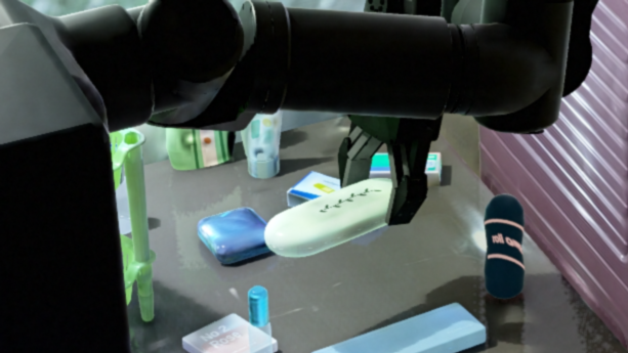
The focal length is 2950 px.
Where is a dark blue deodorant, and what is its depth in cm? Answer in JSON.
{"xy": [503, 221], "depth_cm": 290.1}
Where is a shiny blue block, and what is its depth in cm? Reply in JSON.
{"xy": [241, 239], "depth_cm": 302.0}
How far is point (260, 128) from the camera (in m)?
3.13
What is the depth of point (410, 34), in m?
2.40
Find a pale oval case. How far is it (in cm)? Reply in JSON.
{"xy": [351, 221], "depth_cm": 284.2}
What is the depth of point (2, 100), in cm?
203.9
